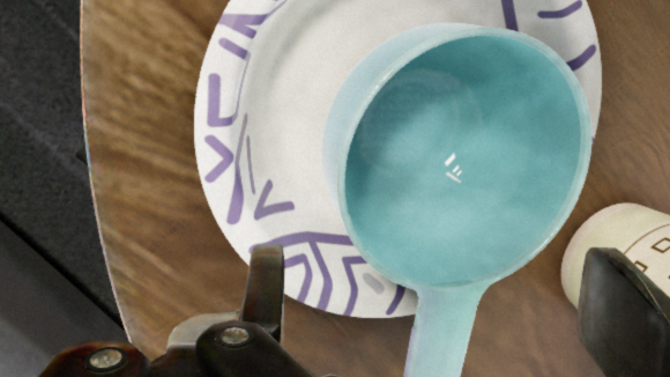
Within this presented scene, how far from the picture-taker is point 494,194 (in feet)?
0.964

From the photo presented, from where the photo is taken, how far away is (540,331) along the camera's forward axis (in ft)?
1.176

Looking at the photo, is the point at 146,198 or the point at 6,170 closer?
the point at 146,198

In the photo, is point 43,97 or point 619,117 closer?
point 619,117

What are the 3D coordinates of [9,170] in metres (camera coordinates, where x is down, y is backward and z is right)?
(-0.031, -1.305, -0.556)

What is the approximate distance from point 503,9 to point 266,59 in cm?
8.9

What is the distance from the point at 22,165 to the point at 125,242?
3.697 ft

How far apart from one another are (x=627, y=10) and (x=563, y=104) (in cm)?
8.0

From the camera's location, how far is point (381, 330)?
1.083 ft

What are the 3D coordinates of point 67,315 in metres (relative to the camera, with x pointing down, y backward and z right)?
(0.201, -1.217, -0.425)

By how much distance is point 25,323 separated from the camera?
1.076m

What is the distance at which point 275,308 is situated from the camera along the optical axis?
13.3 cm

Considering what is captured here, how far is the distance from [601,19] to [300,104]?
131mm

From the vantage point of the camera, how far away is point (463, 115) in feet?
0.981

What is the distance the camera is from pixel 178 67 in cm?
26.6

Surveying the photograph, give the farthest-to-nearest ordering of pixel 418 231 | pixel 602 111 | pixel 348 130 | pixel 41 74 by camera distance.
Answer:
pixel 41 74 > pixel 602 111 > pixel 418 231 > pixel 348 130

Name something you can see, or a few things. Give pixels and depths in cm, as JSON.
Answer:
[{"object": "teal scoop", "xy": [470, 170], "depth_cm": 30.2}]

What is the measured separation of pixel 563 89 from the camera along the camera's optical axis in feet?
0.842
